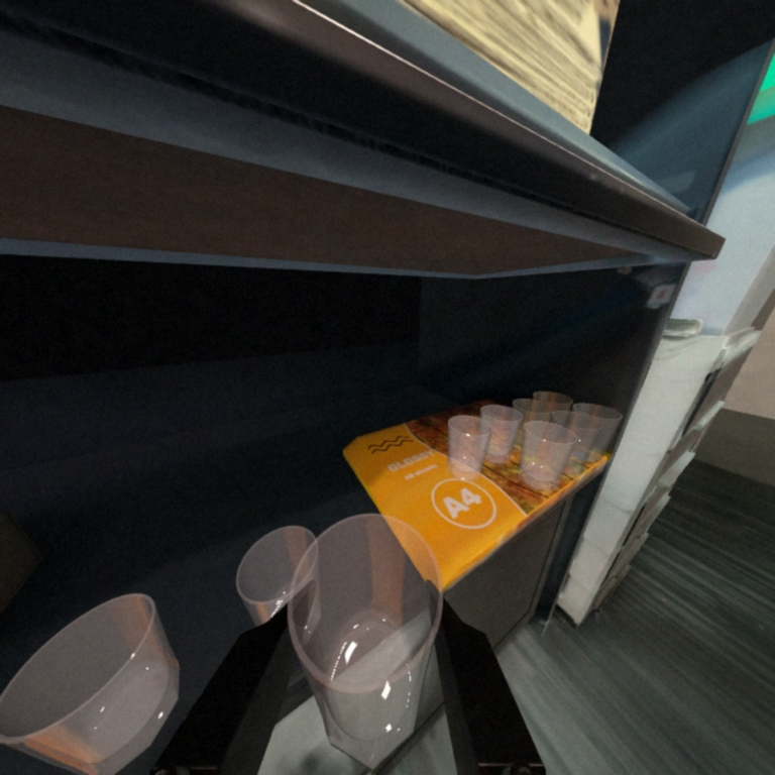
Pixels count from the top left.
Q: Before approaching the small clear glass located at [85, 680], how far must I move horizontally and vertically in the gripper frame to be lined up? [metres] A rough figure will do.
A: left by 0.16 / down by 0.08
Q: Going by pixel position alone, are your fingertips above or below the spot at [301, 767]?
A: above
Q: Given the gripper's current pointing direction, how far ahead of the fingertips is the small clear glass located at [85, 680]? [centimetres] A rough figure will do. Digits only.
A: 4
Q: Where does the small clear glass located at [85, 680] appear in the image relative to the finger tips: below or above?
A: below
